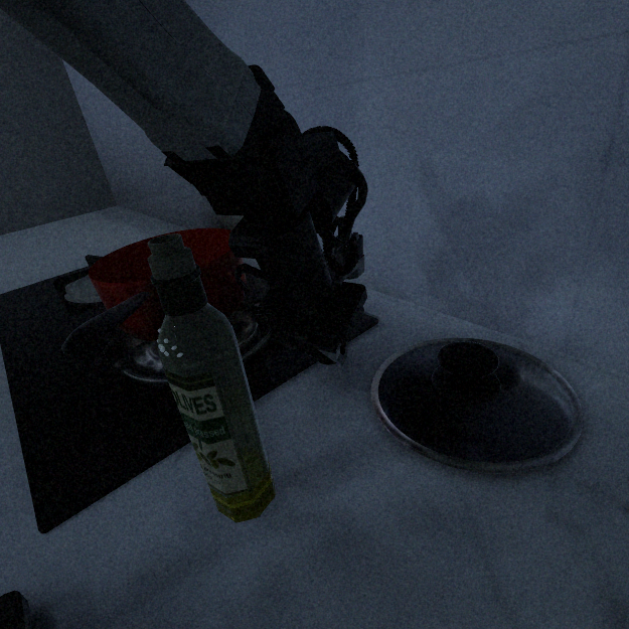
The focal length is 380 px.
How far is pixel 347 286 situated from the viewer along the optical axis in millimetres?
383

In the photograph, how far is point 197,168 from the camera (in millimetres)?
261

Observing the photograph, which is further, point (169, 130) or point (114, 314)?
point (114, 314)

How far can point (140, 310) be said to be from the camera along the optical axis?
0.432 meters

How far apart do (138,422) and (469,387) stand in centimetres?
34.7

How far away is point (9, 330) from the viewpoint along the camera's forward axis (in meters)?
0.673

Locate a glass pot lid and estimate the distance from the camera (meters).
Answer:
(417, 403), 0.374 meters

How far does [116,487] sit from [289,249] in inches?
10.57

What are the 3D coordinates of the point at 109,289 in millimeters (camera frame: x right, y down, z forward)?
(-227, -28, 425)

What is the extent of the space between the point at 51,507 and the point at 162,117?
0.340 meters

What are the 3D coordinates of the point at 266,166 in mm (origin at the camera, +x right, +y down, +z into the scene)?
(-31, -94, 244)

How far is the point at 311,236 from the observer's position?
1.017 feet

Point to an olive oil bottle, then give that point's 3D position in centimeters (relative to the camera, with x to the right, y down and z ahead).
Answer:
[227, 469], at (-6.2, 11.0, 27.5)

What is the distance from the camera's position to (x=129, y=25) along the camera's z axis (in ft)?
0.545

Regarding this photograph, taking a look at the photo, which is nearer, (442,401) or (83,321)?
(442,401)

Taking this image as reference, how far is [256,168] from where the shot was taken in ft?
0.775

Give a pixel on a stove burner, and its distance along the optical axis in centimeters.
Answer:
[118,353], 49.7 centimeters

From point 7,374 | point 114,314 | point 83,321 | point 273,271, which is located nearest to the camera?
point 273,271

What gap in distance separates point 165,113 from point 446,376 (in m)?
0.324

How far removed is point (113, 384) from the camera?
0.488 m
